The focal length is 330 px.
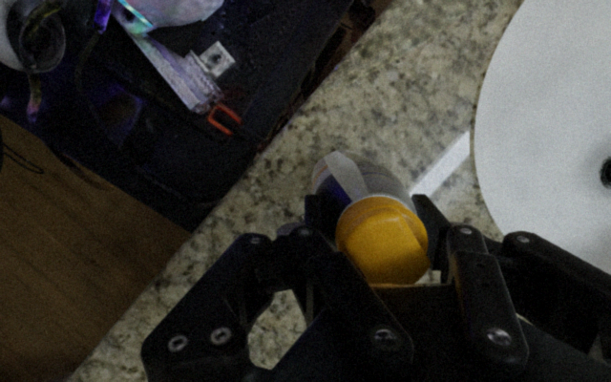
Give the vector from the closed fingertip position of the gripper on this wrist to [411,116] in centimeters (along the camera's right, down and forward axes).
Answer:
(7.8, -8.5, 15.9)

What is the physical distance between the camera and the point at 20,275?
1.269 metres

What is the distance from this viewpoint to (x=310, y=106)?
336mm

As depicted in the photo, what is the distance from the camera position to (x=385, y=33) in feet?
1.068

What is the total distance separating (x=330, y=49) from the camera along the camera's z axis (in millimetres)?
1076

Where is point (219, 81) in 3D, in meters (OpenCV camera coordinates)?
(-0.116, -0.147, 0.438)

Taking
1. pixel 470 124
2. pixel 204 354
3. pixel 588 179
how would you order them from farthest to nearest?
pixel 588 179, pixel 470 124, pixel 204 354

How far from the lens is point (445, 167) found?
13.21 inches

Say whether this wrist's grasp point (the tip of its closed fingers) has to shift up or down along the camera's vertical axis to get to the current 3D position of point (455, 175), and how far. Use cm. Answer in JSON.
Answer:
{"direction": "up", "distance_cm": 2.5}

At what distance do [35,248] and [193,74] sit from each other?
4.267ft

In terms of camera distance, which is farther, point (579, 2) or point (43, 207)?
point (43, 207)

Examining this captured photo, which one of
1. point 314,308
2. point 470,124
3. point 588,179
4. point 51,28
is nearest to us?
point 314,308

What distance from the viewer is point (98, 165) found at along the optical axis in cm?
46.8

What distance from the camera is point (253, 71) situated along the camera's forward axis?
1.429 feet

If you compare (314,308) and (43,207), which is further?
(43,207)

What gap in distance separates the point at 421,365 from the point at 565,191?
1.787 ft

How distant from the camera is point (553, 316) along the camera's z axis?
10.7 centimetres

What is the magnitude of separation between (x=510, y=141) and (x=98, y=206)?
1.324 metres

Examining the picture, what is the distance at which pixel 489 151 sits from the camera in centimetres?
44.6

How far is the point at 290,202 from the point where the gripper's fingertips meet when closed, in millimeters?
179

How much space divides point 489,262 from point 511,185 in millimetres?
437

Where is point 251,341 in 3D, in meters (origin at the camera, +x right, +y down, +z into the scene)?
(-0.060, 0.167, 0.362)

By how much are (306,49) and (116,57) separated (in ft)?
0.843

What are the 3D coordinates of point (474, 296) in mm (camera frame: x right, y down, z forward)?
(44, 27, 84)

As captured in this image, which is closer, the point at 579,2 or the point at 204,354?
the point at 204,354

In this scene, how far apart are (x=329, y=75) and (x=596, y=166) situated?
43.9 centimetres

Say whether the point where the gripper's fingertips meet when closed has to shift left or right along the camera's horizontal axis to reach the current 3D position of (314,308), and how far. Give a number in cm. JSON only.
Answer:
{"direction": "left", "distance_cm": 2.8}
